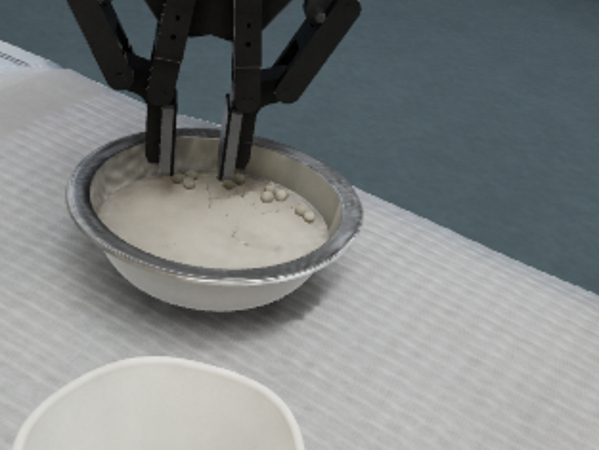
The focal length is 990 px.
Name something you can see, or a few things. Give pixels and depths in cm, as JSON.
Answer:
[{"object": "white cup", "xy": [148, 447], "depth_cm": 30.4}]

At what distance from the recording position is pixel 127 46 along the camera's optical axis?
0.454 metres

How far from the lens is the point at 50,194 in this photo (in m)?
0.518

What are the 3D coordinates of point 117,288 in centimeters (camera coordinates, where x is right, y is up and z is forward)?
(-8.2, -2.8, 45.9)

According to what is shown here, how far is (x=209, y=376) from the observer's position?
0.959 feet

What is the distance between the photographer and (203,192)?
49.5 cm

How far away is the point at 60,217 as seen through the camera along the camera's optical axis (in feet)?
1.646

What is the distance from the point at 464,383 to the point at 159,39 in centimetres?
20.0

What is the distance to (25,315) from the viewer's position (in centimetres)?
43.5

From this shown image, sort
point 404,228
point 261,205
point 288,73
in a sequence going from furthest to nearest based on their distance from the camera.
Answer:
point 404,228 → point 261,205 → point 288,73

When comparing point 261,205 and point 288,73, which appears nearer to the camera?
point 288,73

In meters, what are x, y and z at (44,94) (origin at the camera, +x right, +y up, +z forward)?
(-0.155, 0.080, 0.613)

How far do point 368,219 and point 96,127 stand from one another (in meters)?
0.172

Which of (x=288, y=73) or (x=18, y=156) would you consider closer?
(x=288, y=73)

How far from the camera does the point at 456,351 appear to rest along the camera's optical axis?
0.454 metres

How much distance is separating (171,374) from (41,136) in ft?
1.015

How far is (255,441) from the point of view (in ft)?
0.961

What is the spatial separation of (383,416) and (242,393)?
0.439 ft
